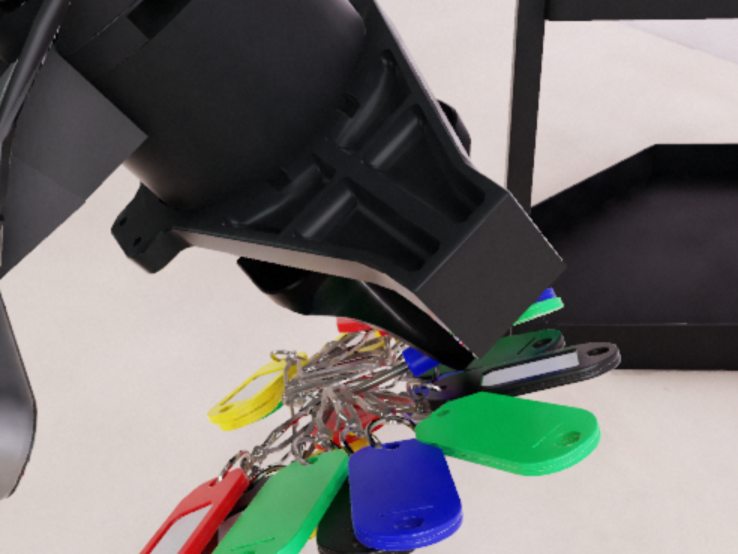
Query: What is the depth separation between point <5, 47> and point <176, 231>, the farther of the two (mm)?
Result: 28 mm.
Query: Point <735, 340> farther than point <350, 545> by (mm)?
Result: 228 mm.
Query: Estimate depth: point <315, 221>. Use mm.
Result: 159 mm.
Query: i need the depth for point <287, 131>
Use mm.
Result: 171 mm.
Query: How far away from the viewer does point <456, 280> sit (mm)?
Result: 133 mm.
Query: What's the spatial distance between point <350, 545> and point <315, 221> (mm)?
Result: 63 mm.
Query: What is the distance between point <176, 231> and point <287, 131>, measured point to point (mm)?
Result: 33 mm.
